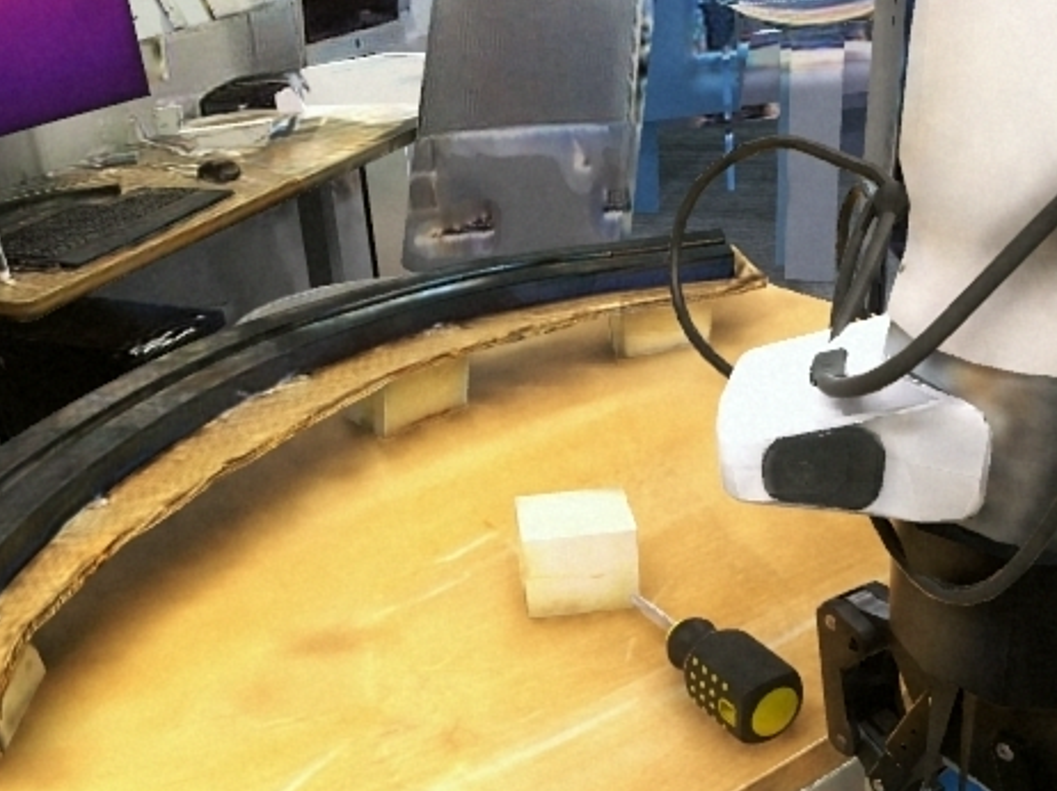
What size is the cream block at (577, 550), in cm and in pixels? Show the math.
Real size ≈ 5.8 cm
Opposite edges: (572, 491), (584, 612)
Size in the image = sqrt((584 - 572)^2 + (612 - 491)^2) = 122 px
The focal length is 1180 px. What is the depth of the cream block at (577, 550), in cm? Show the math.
Depth = focal length * real size / size in the image = 1180 * 5.8 / 122 = 56.1 cm
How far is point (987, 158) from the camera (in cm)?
26.2
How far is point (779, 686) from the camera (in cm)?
45.2
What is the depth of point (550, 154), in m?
1.89
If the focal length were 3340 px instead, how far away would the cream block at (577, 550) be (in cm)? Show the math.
Depth = focal length * real size / size in the image = 3340 * 5.8 / 122 = 158.8 cm
